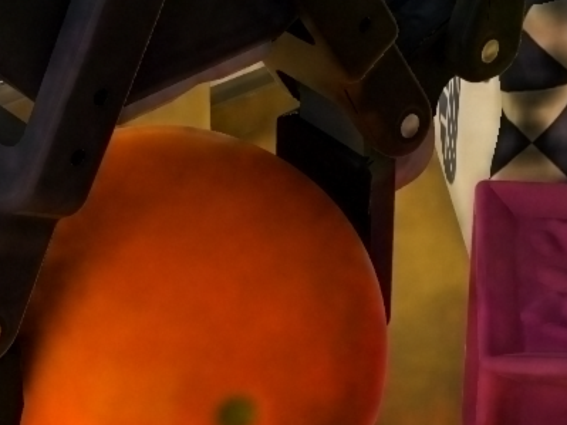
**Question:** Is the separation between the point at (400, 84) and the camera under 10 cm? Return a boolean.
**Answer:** false

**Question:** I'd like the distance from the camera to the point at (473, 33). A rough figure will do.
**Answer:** 34 cm, roughly.

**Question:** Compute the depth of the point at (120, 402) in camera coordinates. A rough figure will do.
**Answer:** Somewhere near 30 cm.

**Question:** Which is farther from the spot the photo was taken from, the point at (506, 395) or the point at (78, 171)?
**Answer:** The point at (506, 395) is the more distant one.

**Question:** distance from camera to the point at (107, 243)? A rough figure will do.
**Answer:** The depth is 31 cm.

